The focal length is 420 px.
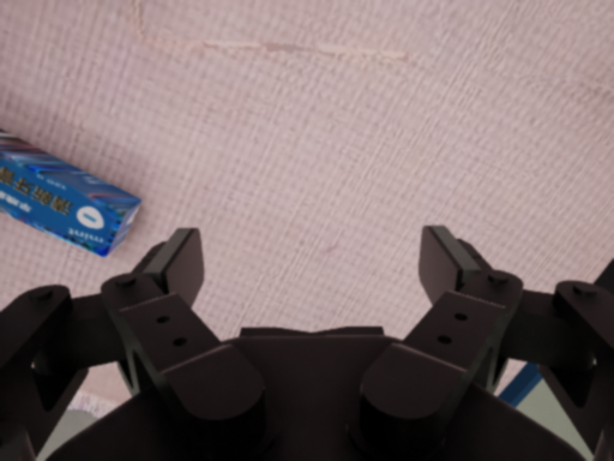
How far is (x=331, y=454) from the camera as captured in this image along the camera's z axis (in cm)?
6.2

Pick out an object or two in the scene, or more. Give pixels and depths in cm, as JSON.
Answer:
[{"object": "blue long box", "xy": [35, 189], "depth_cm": 35.0}]

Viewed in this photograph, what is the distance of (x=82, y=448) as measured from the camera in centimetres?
6.3

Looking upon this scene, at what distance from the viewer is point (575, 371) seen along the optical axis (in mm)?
104

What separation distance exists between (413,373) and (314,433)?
1.8cm

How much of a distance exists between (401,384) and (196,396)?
0.098ft

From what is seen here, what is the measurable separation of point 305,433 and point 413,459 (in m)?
0.016

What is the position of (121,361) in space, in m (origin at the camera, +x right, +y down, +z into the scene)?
(-0.048, 0.034, 0.109)

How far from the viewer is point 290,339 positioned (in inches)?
3.43

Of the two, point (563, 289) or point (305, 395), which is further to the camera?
point (563, 289)

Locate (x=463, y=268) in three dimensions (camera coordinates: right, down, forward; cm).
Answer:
(4.3, 1.0, 11.6)

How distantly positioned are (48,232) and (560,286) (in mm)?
384

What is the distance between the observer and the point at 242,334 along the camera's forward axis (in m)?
0.091

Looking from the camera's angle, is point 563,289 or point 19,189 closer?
point 563,289

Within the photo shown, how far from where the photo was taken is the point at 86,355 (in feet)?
0.346

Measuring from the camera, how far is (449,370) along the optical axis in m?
0.066

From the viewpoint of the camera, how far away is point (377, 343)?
8.5cm
